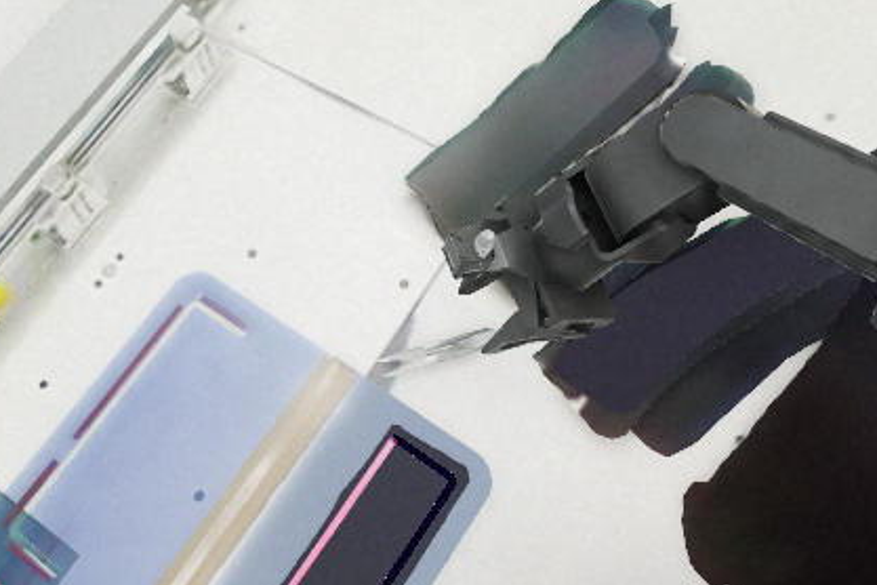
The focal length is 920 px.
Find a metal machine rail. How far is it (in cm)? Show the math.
Pixel: (135, 59)
Endpoints: (42, 26), (157, 132)
Span in pixels = sqrt((157 - 42)^2 + (132 - 26)^2) = 156 px
True span: about 16.1 cm
Distance from the camera = focal length * true span / span in pixels = 920 * 16.1 / 156 = 94.9 cm
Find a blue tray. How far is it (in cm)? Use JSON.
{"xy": [308, 520], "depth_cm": 78.2}
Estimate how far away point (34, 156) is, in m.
0.896
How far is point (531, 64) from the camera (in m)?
0.955
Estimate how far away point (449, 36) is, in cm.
98.4
